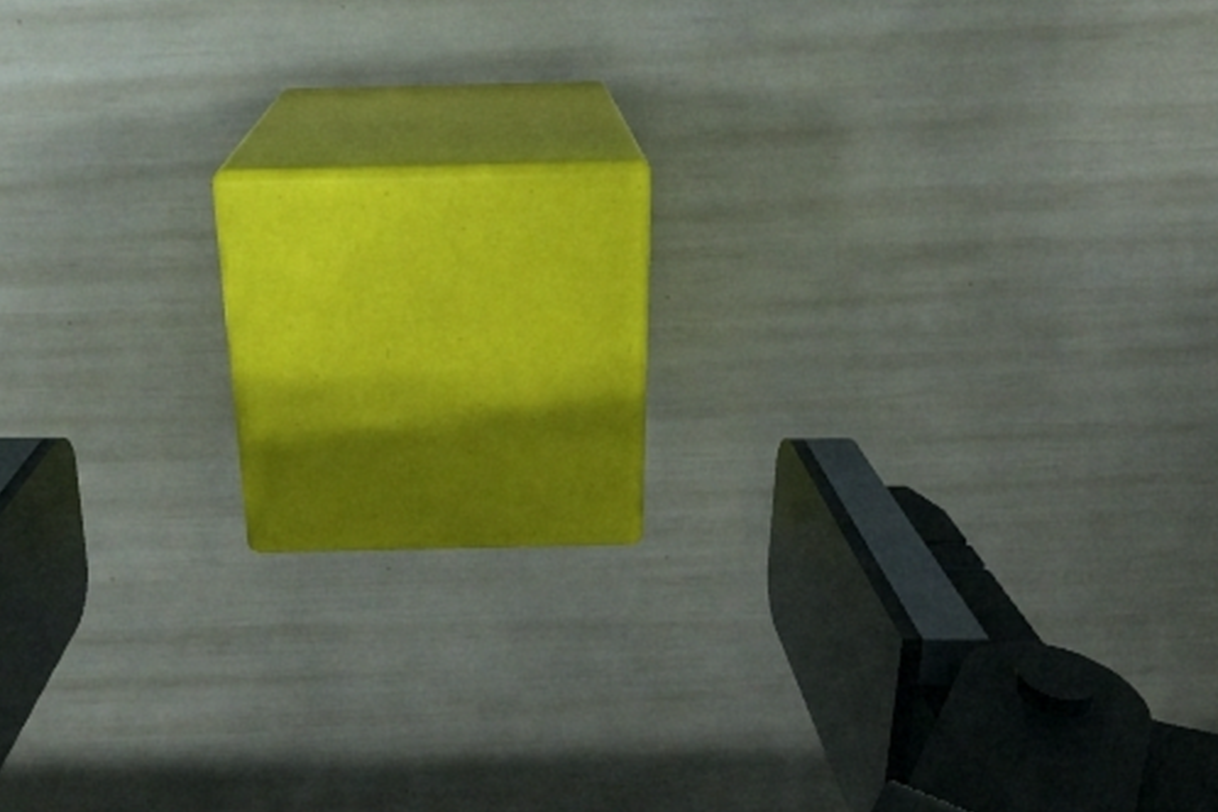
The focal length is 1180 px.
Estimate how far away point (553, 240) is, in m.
0.133
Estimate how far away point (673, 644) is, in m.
0.210
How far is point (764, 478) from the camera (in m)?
0.199
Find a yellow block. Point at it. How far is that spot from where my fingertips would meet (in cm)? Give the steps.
Where the fingertips would meet: at (428, 506), depth ≈ 13.0 cm
Yellow block: at (370, 365), depth ≈ 13.8 cm
Ahead = object depth − fingertip depth = 13.8 − 13.0 = 0.8 cm
Right of the fingertips ≈ -0.7 cm
Down from the fingertips ≈ -1.5 cm
Distance = √(ahead² + right² + down²) = √(0.8² + (-0.7)² + (-1.5)²) = 1.8 cm
